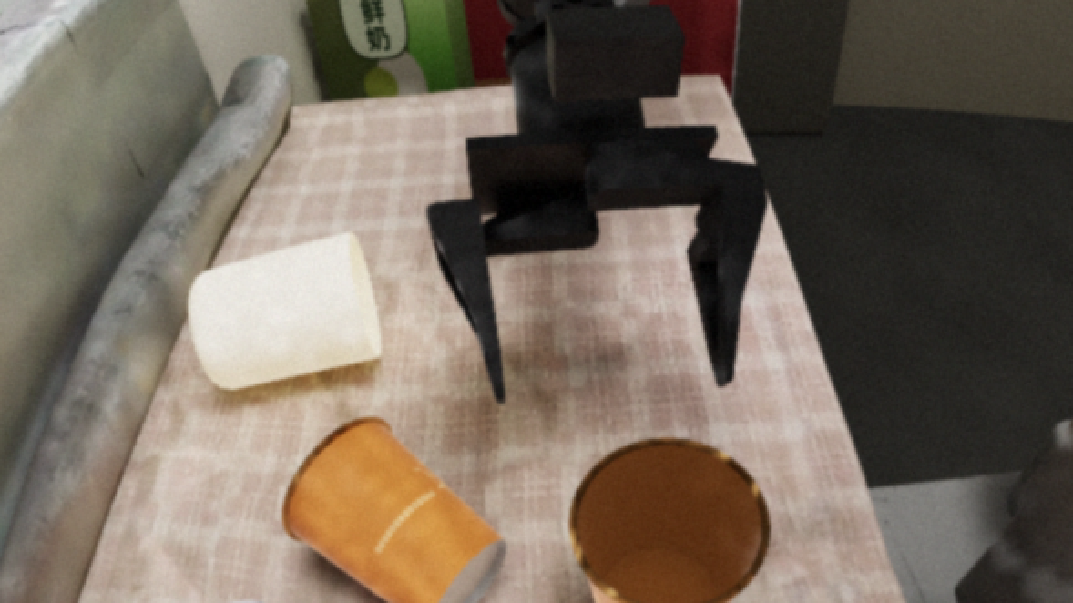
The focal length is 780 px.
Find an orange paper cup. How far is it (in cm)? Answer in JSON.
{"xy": [423, 558], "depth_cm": 31.4}
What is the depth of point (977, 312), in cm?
117.1
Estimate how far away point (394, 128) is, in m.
0.614
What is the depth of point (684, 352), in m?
0.441
